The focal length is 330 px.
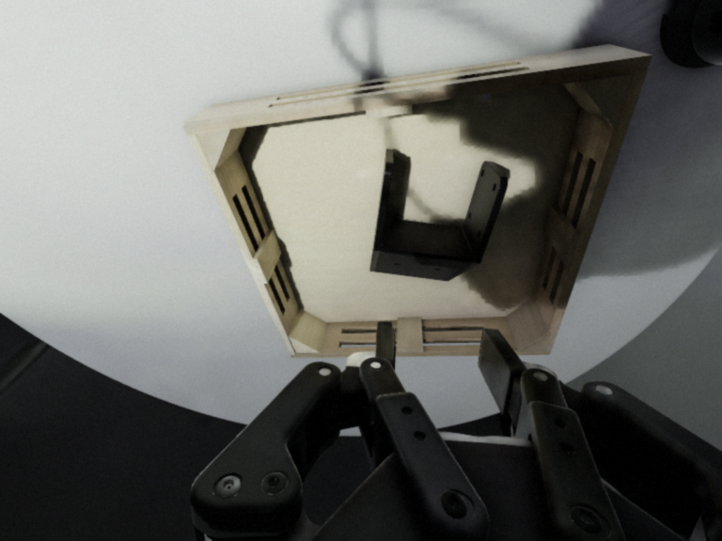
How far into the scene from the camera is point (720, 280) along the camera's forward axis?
1.978 ft

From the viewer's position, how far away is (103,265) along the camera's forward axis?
410 millimetres

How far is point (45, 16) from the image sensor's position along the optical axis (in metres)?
0.247

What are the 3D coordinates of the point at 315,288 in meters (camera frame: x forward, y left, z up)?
(0.402, 0.055, -0.022)

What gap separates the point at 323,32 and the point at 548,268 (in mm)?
292

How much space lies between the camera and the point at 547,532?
0.222ft

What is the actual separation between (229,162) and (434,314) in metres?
0.281

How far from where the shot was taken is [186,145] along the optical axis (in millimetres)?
301

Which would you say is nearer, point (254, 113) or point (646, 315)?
point (254, 113)

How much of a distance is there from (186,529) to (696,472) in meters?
0.993

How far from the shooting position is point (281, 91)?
266 mm

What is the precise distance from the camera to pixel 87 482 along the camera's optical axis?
773mm

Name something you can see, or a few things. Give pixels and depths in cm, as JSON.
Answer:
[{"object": "black angular bracket", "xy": [433, 257], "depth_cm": 27.4}]

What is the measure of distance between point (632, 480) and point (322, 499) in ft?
3.144

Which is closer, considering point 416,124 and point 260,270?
point 416,124

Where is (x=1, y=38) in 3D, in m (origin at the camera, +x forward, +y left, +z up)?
(0.259, 0.280, 0.181)

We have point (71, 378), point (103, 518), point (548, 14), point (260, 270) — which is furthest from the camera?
point (71, 378)

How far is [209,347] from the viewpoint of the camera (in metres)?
0.503
